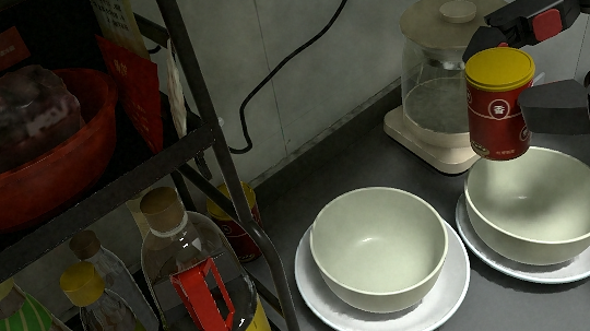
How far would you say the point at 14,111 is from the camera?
322 millimetres

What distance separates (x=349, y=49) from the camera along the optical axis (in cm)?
73.6

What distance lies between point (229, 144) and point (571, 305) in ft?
1.41

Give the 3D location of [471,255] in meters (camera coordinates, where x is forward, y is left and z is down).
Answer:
(0.644, -0.214, 0.108)

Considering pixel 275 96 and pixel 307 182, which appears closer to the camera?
pixel 275 96

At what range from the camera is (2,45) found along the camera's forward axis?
14.51 inches

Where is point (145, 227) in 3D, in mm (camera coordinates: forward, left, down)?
(515, 150, 62)

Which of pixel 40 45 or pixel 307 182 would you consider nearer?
pixel 40 45

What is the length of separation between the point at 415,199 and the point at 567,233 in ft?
0.60

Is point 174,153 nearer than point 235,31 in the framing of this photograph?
Yes

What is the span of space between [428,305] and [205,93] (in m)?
0.37

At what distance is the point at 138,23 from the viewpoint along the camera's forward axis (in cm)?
39.4

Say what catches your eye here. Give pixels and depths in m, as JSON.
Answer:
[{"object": "red can", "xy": [503, 125], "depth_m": 0.508}, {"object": "pale green bowl", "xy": [552, 199], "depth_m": 0.657}]

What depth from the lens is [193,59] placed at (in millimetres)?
355

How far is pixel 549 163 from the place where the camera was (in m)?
0.65

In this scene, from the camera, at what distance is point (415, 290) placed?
1.745 ft

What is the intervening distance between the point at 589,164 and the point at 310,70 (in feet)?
1.32

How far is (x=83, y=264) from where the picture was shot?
0.47m
